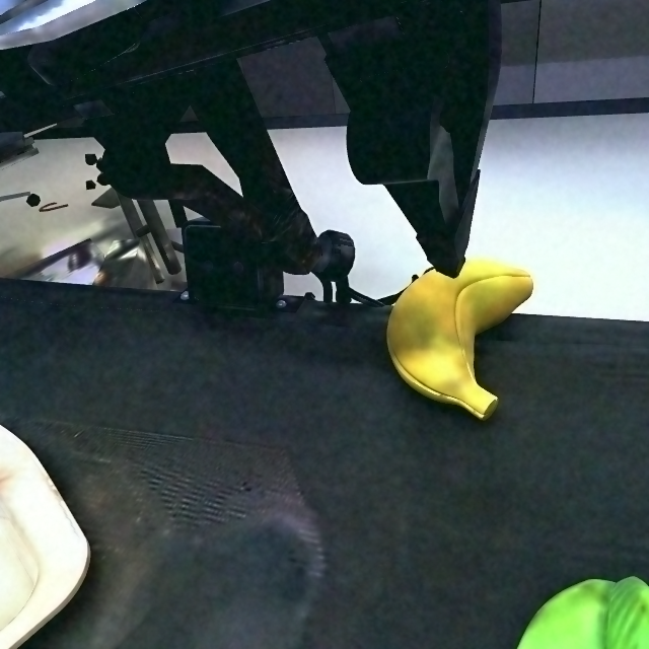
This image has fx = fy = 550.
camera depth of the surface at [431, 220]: 14.3 cm
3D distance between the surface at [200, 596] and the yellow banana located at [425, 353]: 10.9 cm
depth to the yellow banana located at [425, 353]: 20.2 cm
